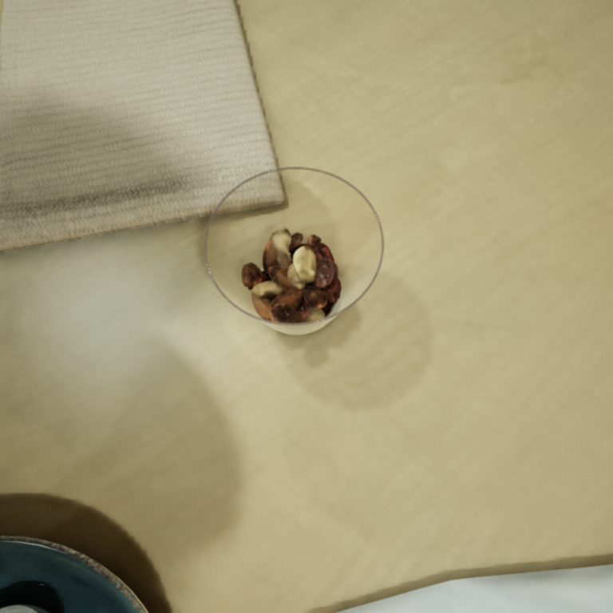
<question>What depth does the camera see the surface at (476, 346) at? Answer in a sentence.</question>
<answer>It's about 29.8 cm away.</answer>
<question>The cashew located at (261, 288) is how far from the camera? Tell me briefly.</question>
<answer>27.8 cm.</answer>
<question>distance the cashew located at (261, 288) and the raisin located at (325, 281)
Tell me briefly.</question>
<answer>About 3.6 cm apart.</answer>
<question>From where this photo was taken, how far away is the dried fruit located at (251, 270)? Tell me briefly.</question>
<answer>28.2 cm.</answer>
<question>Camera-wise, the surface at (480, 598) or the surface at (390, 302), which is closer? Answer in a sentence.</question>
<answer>It's the surface at (480, 598).</answer>
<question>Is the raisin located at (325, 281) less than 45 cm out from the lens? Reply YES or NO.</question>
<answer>YES.</answer>
